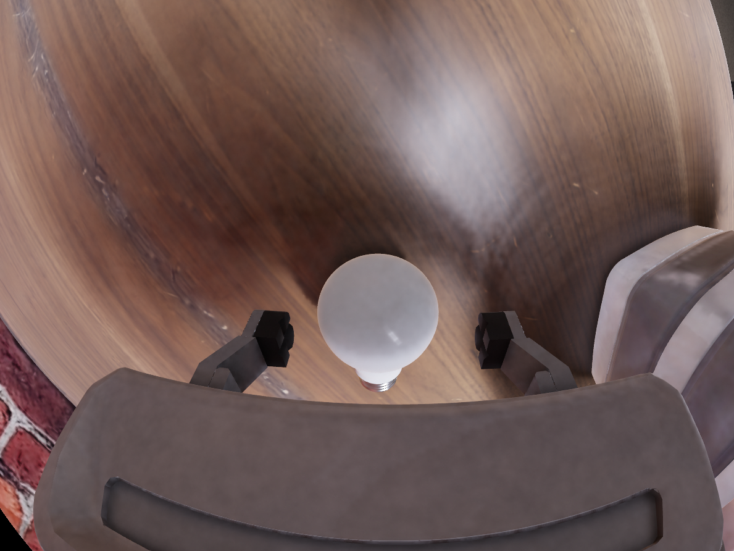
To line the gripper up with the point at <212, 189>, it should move 0.092m to the left and 0.041m up.
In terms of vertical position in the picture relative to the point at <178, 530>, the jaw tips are further up.
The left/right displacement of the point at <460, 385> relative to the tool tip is 0.055m to the right.
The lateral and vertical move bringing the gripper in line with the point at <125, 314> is 0.188m to the left and 0.039m down.
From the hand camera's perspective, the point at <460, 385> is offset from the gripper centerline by 0.118m down.
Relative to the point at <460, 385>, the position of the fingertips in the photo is higher.
